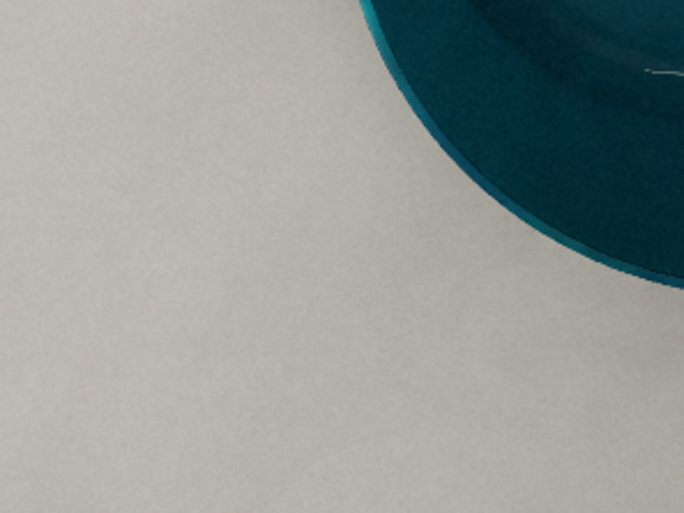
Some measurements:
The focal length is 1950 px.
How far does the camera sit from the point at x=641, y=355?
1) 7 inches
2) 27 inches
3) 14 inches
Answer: 3) 14 inches
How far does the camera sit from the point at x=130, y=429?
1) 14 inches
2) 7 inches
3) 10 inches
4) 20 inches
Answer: 1) 14 inches
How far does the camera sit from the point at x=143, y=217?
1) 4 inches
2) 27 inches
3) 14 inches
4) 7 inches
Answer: 3) 14 inches
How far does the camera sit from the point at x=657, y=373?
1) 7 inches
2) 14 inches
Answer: 2) 14 inches
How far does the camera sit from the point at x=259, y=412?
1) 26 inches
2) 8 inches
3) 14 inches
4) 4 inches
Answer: 3) 14 inches
